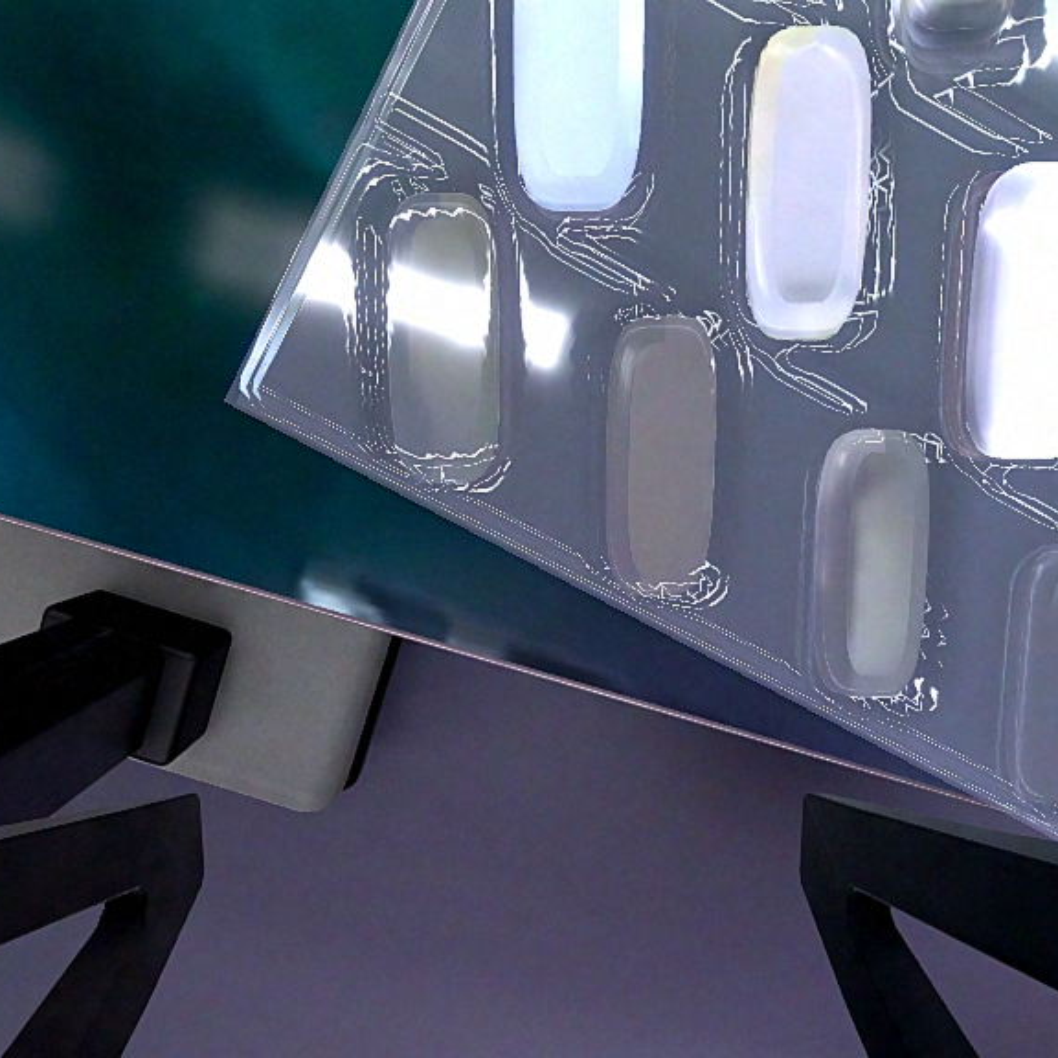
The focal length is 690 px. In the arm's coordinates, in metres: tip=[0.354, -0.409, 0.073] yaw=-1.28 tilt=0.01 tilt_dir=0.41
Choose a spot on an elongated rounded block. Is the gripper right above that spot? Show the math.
Elongated rounded block: pixel (810, 267)
Where the gripper would land: (516, 653)
Gap right in the image ~ 0.070 m
Gap up in the image ~ 0.100 m
Image right, in the arm's axes = (cos(yaw), sin(yaw)) = (cos(-1.28), sin(-1.28)) = (0.287, -0.958)
Image up, in the arm's axes = (-sin(yaw), cos(yaw)) = (0.958, 0.287)
Move = gap right * image right + gap up * image up = 0.070 * (0.287, -0.958) + 0.100 * (0.958, 0.287) = (0.116, -0.038) m
New position = tip + move = (0.354, -0.409) + (0.116, -0.038) = (0.470, -0.447) m
Distance to move = sqrt(0.116**2 + (-0.038)**2) = 0.122 m
Lined up (within 0.02 m)? 0.122 >= 0.02, so no
